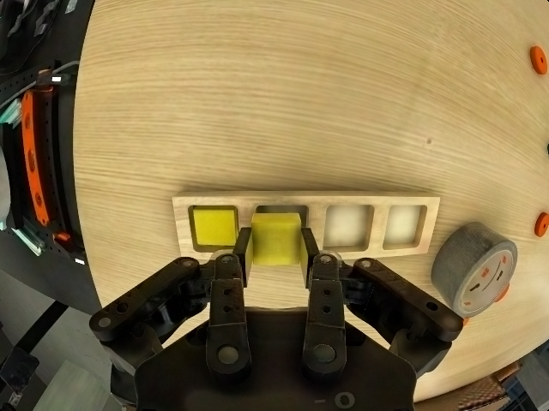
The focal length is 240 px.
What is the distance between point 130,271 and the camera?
206 millimetres

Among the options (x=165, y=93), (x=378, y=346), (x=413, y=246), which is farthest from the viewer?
(x=413, y=246)

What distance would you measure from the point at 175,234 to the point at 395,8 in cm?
26.9

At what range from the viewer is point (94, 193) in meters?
0.179

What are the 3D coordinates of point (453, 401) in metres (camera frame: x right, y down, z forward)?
(0.419, 0.459, 0.296)

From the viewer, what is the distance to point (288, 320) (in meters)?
0.073

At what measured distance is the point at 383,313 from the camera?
86 millimetres

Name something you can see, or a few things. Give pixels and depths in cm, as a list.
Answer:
- orange disc (538, 231): 18.0 cm
- grey tape roll (479, 262): 14.4 cm

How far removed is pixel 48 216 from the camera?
0.225 m

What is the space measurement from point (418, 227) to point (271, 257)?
13.2cm

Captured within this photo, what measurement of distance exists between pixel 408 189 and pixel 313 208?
0.087 meters

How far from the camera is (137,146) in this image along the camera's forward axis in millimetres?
166

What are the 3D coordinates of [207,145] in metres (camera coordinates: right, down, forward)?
(-0.050, -0.045, 0.167)

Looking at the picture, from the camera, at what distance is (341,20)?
0.133 m

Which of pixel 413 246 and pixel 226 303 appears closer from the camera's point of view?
pixel 226 303

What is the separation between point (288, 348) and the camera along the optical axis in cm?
6.2

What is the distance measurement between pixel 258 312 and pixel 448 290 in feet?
0.645

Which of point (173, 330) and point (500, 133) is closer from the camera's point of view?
point (173, 330)
